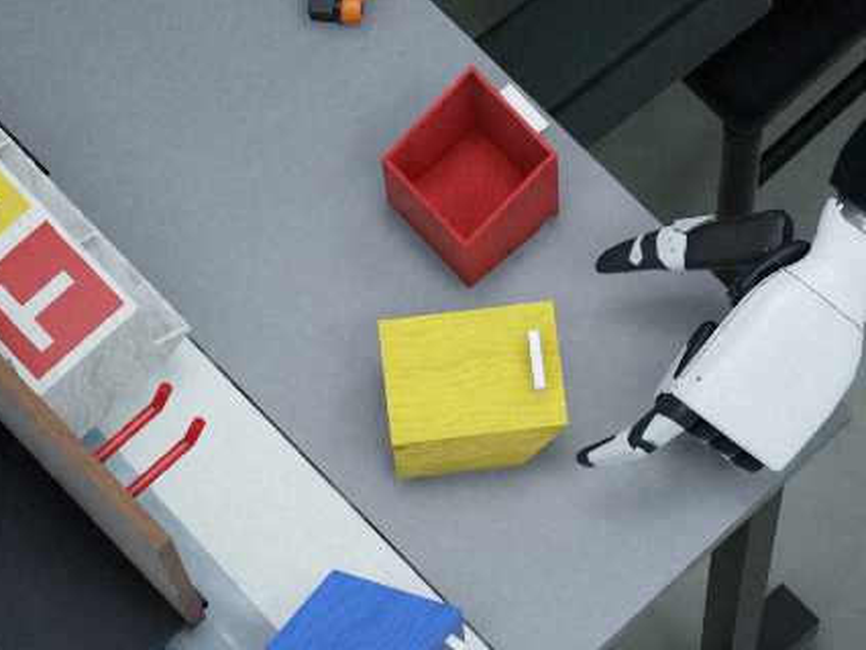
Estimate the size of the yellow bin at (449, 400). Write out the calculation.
Actual span ≈ 9.7 cm
Opposite edges: (387, 400), (561, 379)
Span in pixels = sqrt((561 - 387)^2 + (400 - 379)^2) = 175 px
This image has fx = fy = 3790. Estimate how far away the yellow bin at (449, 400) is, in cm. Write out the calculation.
Distance from the camera = focal length * actual span / span in pixels = 3790 * 9.7 / 175 = 210.1 cm
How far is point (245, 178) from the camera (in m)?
2.208
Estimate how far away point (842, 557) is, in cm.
287.5
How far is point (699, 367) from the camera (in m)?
2.034
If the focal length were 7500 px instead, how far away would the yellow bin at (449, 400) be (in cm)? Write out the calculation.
Distance from the camera = focal length * actual span / span in pixels = 7500 * 9.7 / 175 = 415.7 cm
